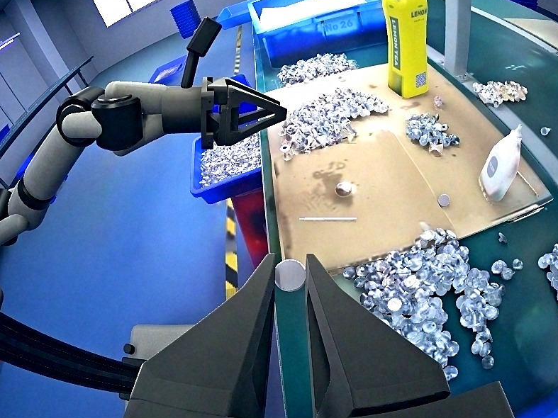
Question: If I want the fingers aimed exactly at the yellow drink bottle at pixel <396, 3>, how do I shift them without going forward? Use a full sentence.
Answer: To point right at the yellow drink bottle at pixel <396, 3>, I need to shift 15.5 centimetres to the right and 18.0 centimetres up.

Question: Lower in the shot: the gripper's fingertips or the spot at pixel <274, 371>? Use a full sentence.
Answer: In the shot, the spot at pixel <274, 371> appears lower than the gripper's fingertips.

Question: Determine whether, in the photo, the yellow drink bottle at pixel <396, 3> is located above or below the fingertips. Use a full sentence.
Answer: In the photo, the yellow drink bottle at pixel <396, 3> is above the fingertips.

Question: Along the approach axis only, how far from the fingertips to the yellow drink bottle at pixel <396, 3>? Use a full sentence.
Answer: To be level with the yellow drink bottle at pixel <396, 3>, the gripper must still advance 31.1 centimetres.

